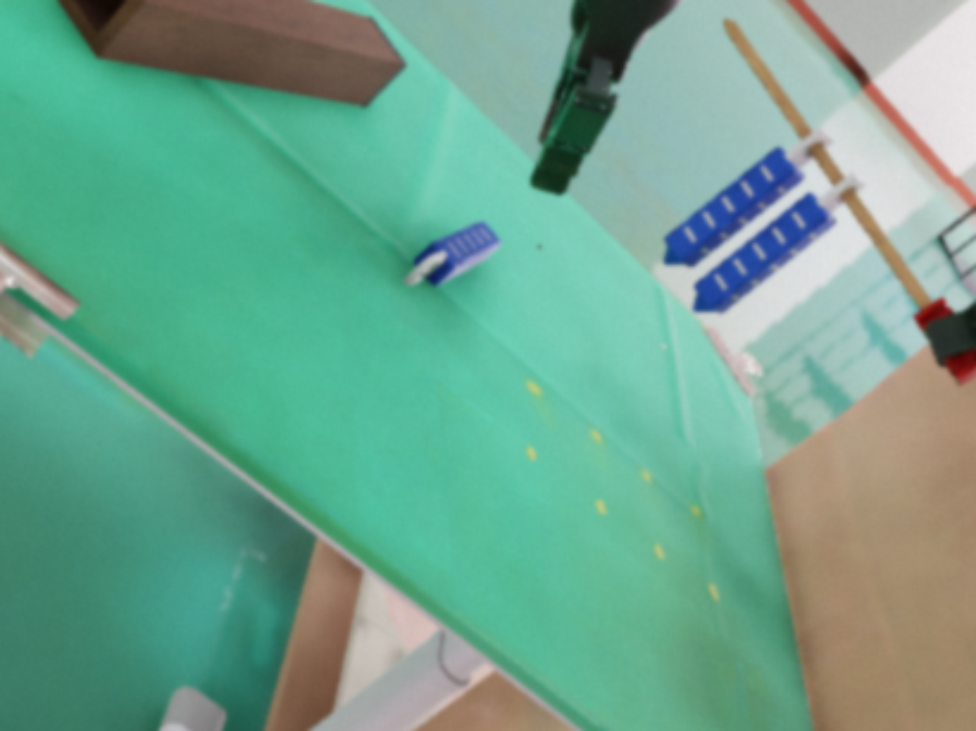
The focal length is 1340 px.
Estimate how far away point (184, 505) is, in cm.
160.5
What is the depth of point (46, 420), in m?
1.518
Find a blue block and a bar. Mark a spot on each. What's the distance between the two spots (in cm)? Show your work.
Blue block: at (434, 263), depth ≈ 78.9 cm
Bar: at (931, 313), depth ≈ 76.0 cm
Gap across the image ≈ 28.6 cm
Depth gap = 78.9 - 76.0 = 2.9 cm
Distance = sqrt(gap across the image^2 + depth gap^2) = sqrt(28.6^2 + 2.9^2) = 28.7 cm
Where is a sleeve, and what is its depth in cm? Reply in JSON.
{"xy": [196, 39], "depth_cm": 72.4}
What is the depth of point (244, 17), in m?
0.746
